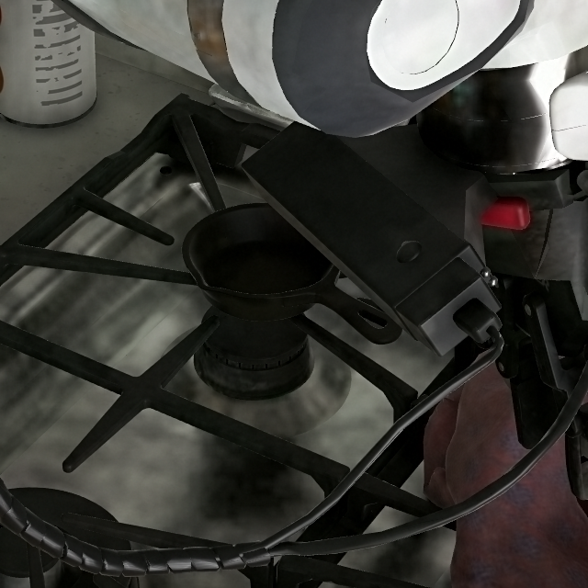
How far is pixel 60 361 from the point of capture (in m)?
1.284

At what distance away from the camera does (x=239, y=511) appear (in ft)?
4.257

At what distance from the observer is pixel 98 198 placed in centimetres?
140.4

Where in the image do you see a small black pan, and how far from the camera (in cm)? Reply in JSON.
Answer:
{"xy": [240, 240], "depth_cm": 136.4}

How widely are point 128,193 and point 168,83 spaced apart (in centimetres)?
14.3

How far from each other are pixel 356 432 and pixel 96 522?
0.729 ft

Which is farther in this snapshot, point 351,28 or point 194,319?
point 194,319

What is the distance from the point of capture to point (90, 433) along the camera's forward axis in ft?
4.060

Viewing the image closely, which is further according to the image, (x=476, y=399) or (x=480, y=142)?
(x=476, y=399)

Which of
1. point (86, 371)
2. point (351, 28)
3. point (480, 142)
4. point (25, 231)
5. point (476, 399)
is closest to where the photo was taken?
point (351, 28)

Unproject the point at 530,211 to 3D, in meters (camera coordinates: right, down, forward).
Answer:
(0.093, -0.032, 0.896)

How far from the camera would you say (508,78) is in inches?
33.54

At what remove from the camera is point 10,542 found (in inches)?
47.44

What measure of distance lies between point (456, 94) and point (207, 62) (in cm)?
10.9

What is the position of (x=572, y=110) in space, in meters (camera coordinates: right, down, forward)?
(0.104, -0.069, 0.857)

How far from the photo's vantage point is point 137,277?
1.352 meters

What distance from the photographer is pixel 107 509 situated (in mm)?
1296

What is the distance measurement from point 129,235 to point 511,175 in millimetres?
589
